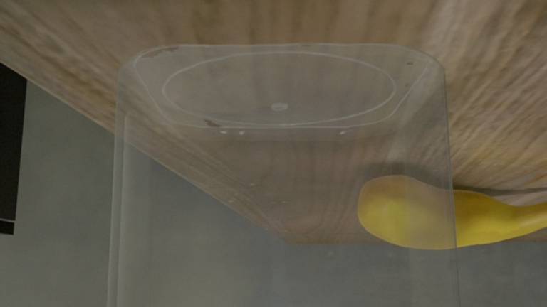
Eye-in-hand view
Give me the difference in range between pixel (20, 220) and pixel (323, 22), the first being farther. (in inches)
34 in
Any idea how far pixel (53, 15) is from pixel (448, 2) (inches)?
3 in
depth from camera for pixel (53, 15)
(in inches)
5 in
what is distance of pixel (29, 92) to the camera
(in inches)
41 in
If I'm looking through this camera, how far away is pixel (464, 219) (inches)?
14 in
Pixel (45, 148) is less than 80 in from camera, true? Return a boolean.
True
